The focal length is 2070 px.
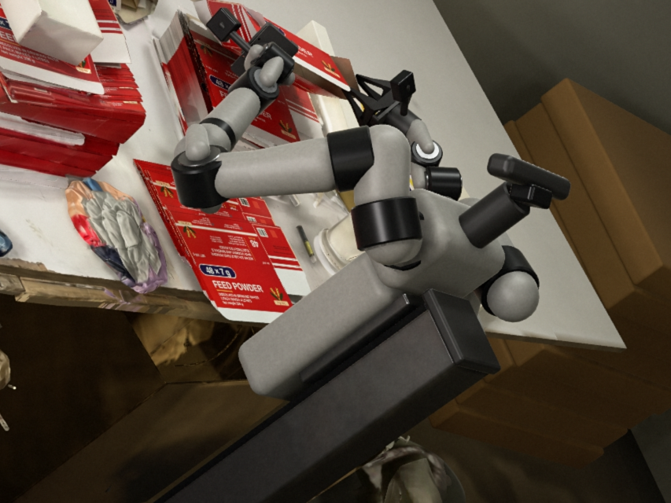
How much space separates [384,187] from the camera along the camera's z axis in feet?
9.61

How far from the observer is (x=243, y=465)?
3171 mm

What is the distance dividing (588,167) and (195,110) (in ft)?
7.02

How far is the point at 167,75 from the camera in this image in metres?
3.64

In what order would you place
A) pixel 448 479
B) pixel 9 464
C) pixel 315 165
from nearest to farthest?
pixel 315 165 → pixel 9 464 → pixel 448 479

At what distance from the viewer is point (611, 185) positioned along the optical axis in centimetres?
544.8

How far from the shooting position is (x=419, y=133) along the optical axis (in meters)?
3.59

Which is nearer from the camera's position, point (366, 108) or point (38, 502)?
point (366, 108)

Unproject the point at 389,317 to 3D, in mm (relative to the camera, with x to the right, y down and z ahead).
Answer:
(80, 98, 3051)

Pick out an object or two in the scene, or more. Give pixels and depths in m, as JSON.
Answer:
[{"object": "red carton", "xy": [256, 285], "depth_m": 3.391}]

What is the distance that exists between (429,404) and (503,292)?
0.678 ft

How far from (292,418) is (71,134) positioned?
0.54 metres

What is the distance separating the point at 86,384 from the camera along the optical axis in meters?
3.85

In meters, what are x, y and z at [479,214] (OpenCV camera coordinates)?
(0.211, -0.055, 3.025)

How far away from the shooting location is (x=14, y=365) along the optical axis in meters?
3.98

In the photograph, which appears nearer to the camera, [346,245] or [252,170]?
[252,170]

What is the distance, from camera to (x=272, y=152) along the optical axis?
296.4cm

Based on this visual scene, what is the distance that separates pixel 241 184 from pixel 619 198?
2.61 metres
